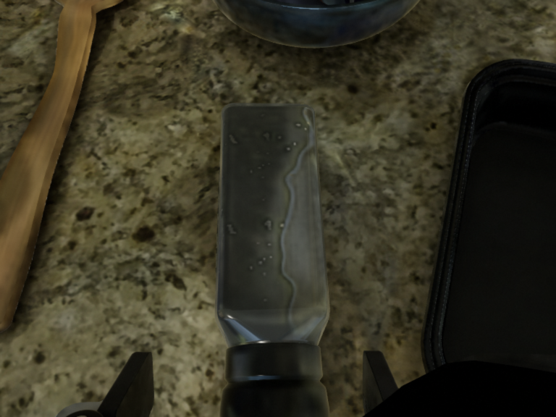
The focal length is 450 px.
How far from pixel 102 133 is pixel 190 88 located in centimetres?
6.9

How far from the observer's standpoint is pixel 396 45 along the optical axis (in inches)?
13.36

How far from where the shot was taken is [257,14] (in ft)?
0.926

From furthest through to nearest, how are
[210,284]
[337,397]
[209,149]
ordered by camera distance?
[209,149]
[210,284]
[337,397]

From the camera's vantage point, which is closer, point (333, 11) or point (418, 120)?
point (333, 11)

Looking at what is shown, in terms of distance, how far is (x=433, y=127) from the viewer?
31.0cm

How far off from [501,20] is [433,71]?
78 mm

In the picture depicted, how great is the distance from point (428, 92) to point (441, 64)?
1.11 inches

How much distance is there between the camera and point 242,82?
1.066 ft

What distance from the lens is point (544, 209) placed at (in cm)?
28.3

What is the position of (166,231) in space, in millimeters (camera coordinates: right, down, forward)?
(-70, 14, 279)

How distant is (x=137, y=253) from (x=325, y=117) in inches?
6.11

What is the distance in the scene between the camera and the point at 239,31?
34.4 centimetres

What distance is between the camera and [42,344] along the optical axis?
9.93 inches

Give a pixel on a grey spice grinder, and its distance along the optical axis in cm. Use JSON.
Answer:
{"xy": [282, 257], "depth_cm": 21.5}

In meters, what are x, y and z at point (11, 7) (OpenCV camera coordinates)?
(-0.209, -0.158, 0.352)

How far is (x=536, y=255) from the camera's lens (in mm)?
271

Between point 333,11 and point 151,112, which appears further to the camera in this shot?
point 151,112
